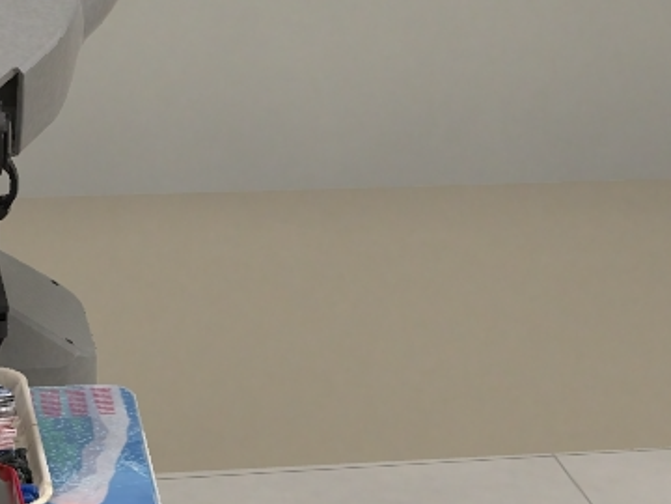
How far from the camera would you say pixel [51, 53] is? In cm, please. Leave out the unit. 139
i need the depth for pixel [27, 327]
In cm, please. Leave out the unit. 191
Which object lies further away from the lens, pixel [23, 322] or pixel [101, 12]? pixel [23, 322]
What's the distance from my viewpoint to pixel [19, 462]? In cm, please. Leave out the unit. 138
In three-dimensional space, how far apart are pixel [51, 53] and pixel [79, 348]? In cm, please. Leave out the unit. 60
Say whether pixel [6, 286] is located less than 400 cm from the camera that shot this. yes
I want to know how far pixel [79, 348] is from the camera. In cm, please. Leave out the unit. 193
